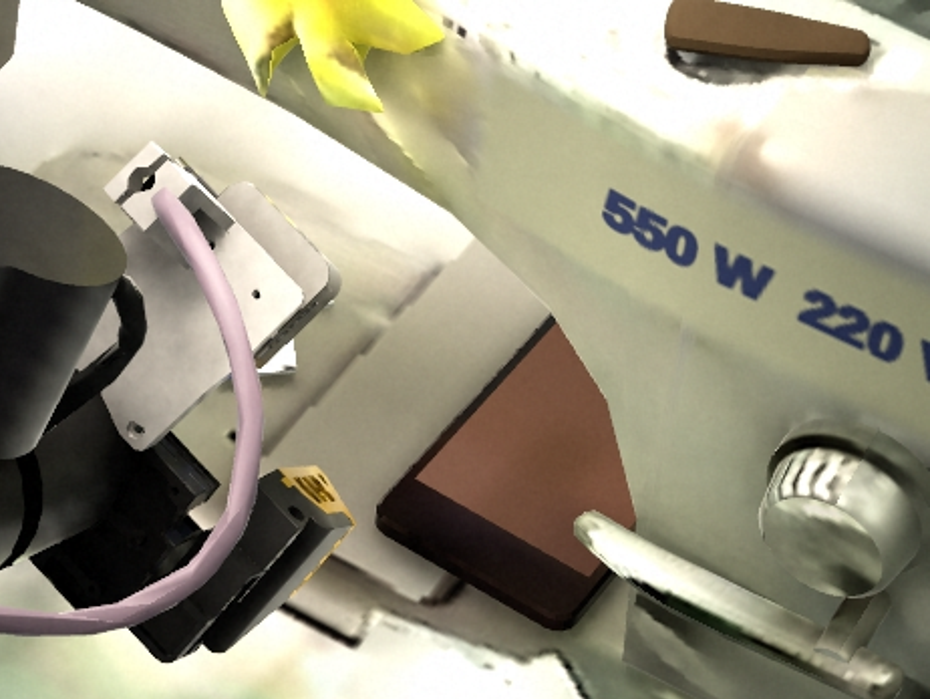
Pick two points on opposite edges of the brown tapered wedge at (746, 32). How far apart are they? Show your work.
True size ≈ 6.0 cm
Edge pixels: (664, 21), (871, 49)
Size in pixels = √((871 - 664)² + (49 - 21)²) = 209 px
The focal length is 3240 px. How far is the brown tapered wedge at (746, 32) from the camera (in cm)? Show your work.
Distance = focal length × true size / size in pixels = 3240 × 6.0 / 209 = 93.0 cm
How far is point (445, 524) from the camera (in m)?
1.106
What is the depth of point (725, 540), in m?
1.011
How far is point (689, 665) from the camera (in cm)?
106.0
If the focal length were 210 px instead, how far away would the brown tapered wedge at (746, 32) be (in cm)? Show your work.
Distance = focal length × true size / size in pixels = 210 × 6.0 / 209 = 6.0 cm
